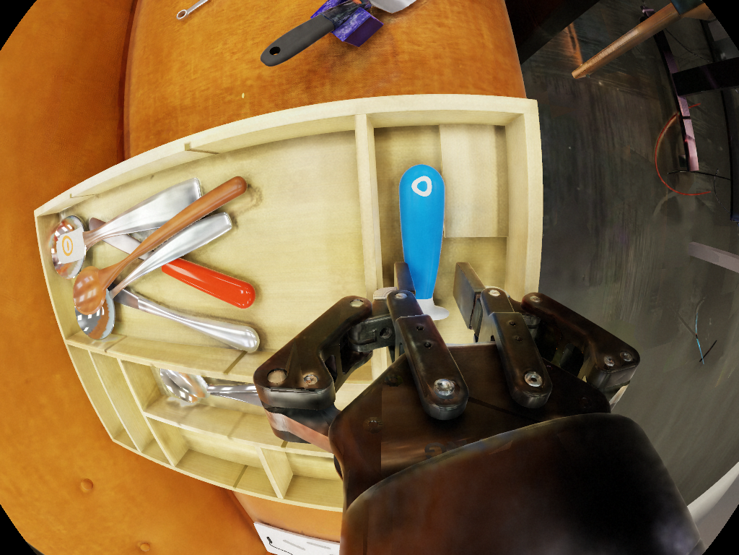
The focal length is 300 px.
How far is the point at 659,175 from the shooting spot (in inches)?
23.69

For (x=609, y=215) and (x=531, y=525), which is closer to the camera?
(x=531, y=525)

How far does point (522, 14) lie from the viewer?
264 mm

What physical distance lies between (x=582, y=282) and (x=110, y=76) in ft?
3.812

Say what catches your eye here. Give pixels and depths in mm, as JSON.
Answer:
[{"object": "red handled utensil", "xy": [218, 284], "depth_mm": 179}, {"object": "brown spoon", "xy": [83, 297], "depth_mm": 194}, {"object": "silver serving utensil", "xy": [221, 222], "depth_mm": 172}, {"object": "black handled slotted spatula", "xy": [353, 23], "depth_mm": 199}]

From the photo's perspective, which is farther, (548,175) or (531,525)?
(548,175)

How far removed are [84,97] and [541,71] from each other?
96.9 centimetres

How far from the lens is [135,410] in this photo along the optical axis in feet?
0.812

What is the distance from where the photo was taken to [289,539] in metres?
0.497

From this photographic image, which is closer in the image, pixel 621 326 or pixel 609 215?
pixel 609 215

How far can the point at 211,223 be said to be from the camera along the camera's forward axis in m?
0.172

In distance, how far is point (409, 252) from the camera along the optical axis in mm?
157

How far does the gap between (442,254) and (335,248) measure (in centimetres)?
6.2

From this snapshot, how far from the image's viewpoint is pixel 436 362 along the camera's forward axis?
7.9 cm

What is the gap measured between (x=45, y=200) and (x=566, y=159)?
1040 mm

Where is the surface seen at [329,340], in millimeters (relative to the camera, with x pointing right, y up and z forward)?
(-13, -21, 97)

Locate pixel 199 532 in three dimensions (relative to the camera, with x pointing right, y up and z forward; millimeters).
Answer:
(-340, -511, 372)

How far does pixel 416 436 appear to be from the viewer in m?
0.064
